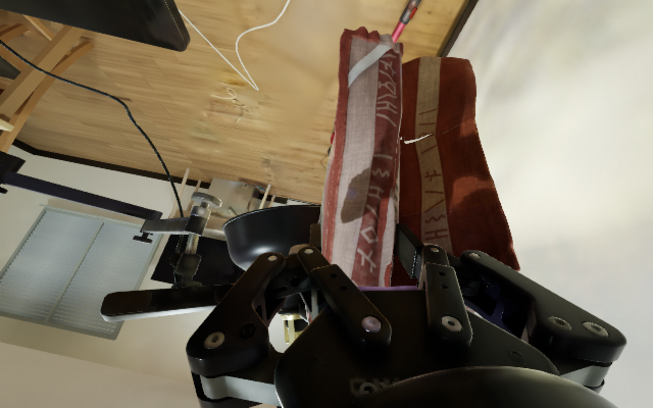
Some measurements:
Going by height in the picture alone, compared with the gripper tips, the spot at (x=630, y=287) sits lower.
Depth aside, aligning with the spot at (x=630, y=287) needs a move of 35.7 cm right and 11.1 cm down.
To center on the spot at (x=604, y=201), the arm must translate right.
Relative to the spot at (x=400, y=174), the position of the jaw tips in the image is lower.
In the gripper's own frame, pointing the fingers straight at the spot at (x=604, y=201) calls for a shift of 38.1 cm right and 2.3 cm down.
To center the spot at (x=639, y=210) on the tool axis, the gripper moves 37.7 cm right and 2.2 cm down.
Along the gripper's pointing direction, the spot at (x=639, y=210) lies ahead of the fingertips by 10.2 cm.
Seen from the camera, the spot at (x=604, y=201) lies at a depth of 32.4 cm.
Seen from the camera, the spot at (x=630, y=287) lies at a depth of 28.0 cm.
